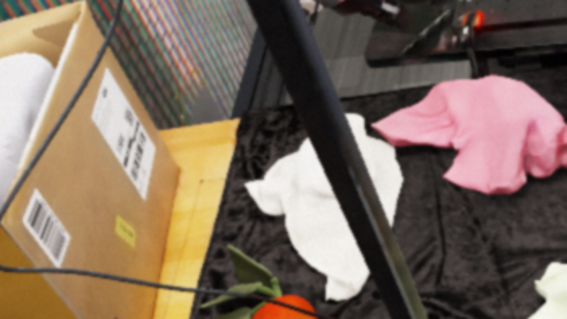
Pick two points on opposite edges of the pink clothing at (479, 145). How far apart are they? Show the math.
Physical size ≈ 17.0 cm
Opposite edges: (456, 184), (521, 81)
Apparent size = √((521 − 456)² + (184 − 81)²) = 122 px
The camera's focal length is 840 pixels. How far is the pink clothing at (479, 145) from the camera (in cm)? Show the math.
Depth = focal length × physical size / apparent size = 840 × 17.0 / 122 = 117.0 cm
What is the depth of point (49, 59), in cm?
114.4
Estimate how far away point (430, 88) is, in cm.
127.4
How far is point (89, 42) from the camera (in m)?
1.078
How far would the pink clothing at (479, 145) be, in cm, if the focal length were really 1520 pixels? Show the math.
Depth = focal length × physical size / apparent size = 1520 × 17.0 / 122 = 211.8 cm
